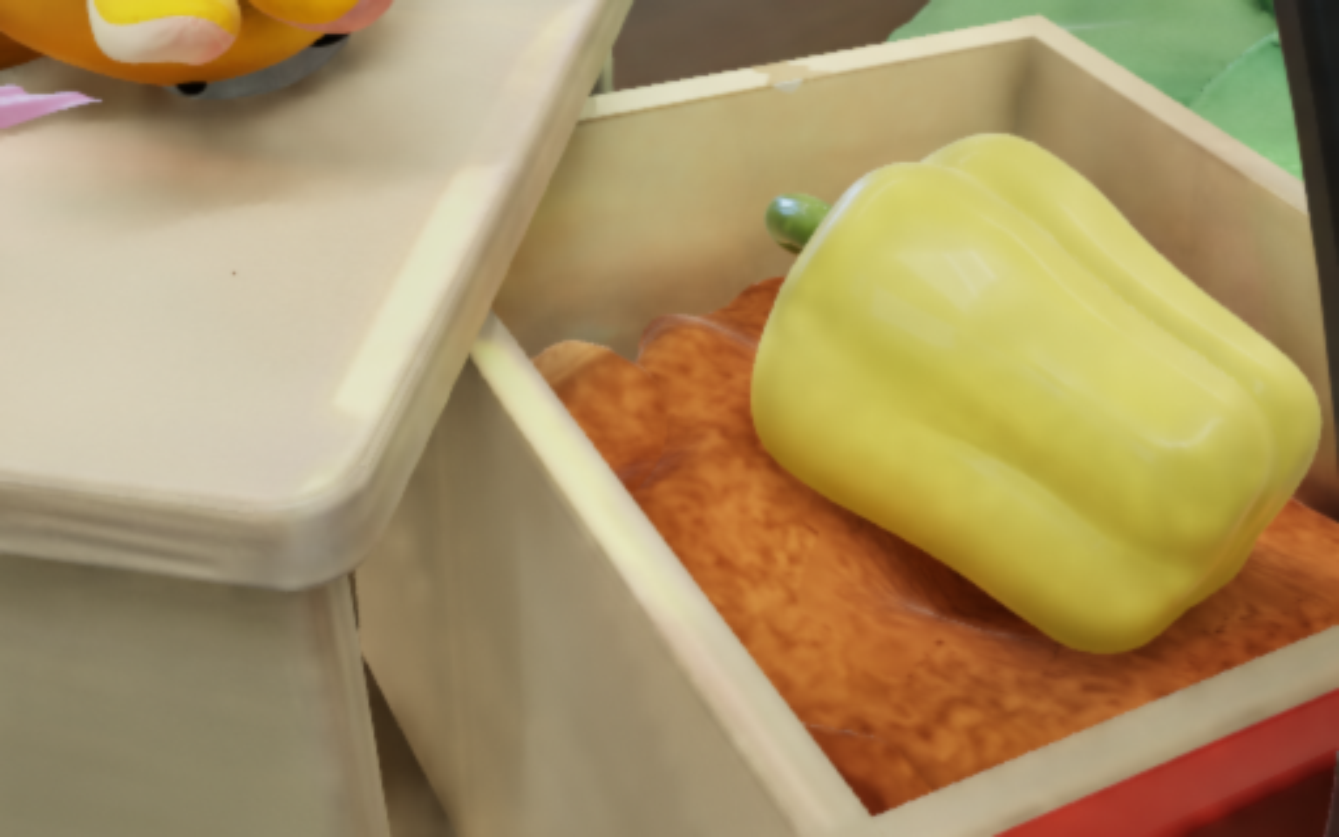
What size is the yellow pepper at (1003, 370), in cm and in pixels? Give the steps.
True size ≈ 7.3 cm
Endpoints: (768, 206), (1254, 546)
Size in pixels = √((1254 - 768)² + (546 - 206)²) = 593 px
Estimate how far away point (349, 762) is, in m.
0.161
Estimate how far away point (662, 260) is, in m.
0.232
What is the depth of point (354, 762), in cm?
16.2
